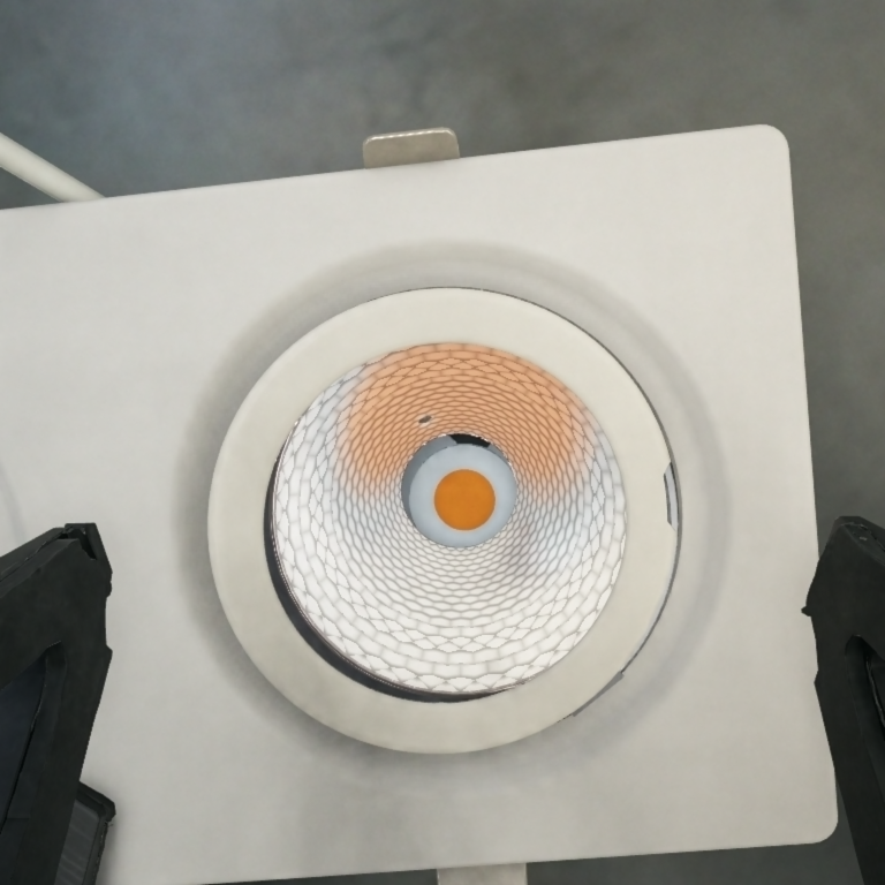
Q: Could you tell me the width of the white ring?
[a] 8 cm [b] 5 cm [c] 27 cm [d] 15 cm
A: [a]
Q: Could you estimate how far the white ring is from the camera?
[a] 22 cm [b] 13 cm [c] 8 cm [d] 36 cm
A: [b]
